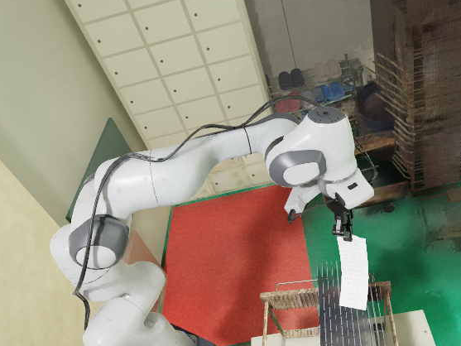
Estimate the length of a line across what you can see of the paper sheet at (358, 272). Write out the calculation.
Physical size ≈ 6.9 cm
Opposite edges: (341, 273), (368, 272)
Size in the image = √((368 - 341)² + (273 - 272)²) = 27 px
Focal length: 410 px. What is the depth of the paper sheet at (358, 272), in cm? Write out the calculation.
Depth = focal length × physical size / size in the image = 410 × 6.9 / 27 = 104.8 cm
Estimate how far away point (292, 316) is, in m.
2.390
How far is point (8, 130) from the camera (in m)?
1.723
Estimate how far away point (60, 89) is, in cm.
217.3
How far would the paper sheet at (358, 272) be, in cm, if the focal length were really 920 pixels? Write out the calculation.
Depth = focal length × physical size / size in the image = 920 × 6.9 / 27 = 235.1 cm
